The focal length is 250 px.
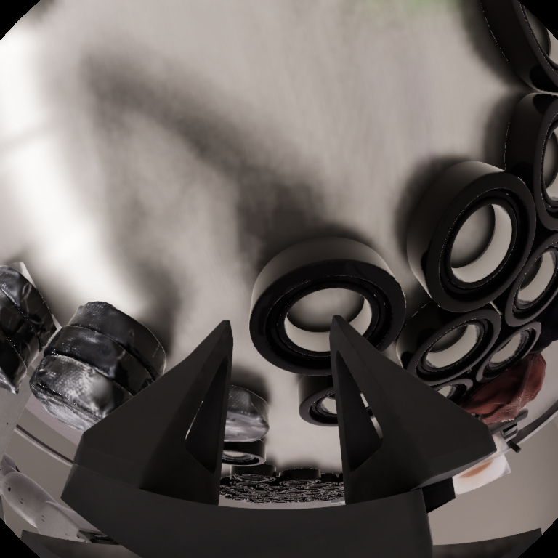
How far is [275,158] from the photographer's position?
0.088m

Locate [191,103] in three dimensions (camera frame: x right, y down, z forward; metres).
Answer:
(-0.033, -0.065, 0.075)

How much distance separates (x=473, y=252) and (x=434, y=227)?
0.183ft

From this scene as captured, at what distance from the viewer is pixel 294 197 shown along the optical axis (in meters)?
0.097

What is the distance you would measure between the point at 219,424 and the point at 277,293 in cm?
5.6

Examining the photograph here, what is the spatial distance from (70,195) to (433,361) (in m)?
0.239

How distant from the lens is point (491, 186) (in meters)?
0.069

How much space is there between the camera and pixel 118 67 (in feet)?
0.200

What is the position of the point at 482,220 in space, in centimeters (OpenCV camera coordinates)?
(10.6, -3.1, 10.0)

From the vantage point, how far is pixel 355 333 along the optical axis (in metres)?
0.084

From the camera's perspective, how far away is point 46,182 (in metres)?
0.085

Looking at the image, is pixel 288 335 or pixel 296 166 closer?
pixel 296 166

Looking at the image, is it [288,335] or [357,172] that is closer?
[357,172]

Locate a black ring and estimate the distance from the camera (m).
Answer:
(275, 301), 0.100 m

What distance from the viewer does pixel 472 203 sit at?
0.078 metres

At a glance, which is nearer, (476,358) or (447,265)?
(447,265)

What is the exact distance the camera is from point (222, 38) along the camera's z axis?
6.0cm

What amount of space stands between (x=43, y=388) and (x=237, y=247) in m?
0.122
